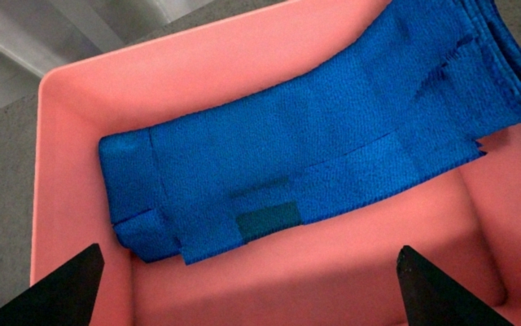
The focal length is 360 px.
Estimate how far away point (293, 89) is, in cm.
30.6
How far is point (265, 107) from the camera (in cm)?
30.6
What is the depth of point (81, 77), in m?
0.284
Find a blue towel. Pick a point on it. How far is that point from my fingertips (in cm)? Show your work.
Where the fingertips would meet: pixel (249, 255), depth ≈ 10.5 cm
Blue towel: pixel (356, 111), depth ≈ 28.2 cm
Forward = object depth - fingertip depth = 28.2 - 10.5 = 17.7 cm
Right of the fingertips ≈ 7.8 cm
Down from the fingertips ≈ -6.7 cm
Straight-line distance = sqrt(forward^2 + right^2 + down^2) = sqrt(17.7^2 + 7.8^2 + (-6.7)^2) = 20.5 cm
